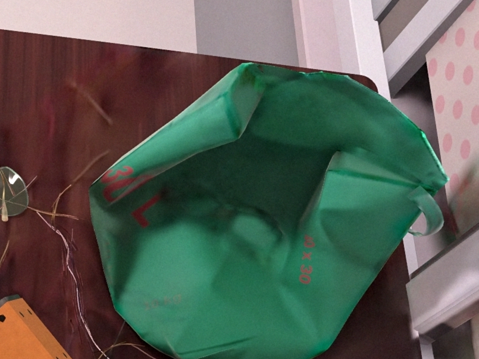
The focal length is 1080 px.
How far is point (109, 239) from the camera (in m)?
1.18
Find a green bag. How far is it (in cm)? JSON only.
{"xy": [272, 240], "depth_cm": 120.3}
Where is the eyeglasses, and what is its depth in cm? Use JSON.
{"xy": [15, 202], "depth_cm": 120.3}
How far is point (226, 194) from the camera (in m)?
1.20
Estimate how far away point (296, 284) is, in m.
1.17
